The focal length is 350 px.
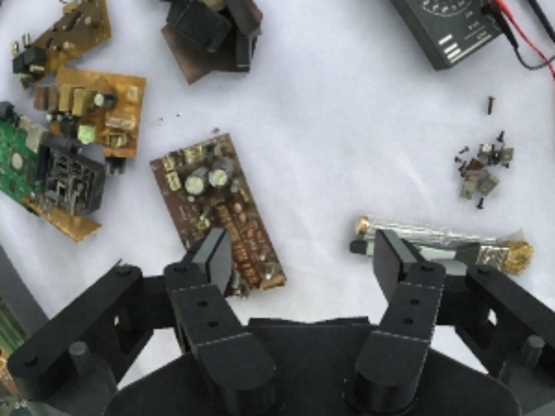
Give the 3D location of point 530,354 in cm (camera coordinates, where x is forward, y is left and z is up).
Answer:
(6.3, -5.8, -3.8)

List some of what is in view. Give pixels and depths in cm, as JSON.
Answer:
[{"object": "dark grey multimeter", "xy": [452, 34], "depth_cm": 21.9}, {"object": "green circuit board", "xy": [4, 150], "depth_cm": 29.9}, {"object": "brown circuit board", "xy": [191, 206], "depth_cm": 30.0}, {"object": "small board", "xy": [197, 30], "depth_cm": 22.7}]

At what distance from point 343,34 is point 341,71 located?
0.031 meters

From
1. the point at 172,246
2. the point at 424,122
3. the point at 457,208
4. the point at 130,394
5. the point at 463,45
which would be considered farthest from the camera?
the point at 172,246

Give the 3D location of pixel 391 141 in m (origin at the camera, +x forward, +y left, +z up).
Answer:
(0.277, -0.095, 0.054)

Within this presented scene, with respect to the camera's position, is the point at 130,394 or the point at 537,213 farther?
the point at 537,213

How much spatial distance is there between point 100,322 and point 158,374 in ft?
0.089

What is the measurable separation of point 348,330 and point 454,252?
0.256m

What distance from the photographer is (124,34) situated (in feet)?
0.859

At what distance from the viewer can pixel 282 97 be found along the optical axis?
27.1 centimetres

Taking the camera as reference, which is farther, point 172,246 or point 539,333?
point 172,246

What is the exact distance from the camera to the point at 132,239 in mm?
320

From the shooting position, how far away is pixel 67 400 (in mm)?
61

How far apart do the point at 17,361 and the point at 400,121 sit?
0.942ft

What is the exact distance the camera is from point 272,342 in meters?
0.078

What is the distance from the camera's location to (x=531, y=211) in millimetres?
289

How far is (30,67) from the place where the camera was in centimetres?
25.3

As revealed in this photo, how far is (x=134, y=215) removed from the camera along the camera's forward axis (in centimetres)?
31.2
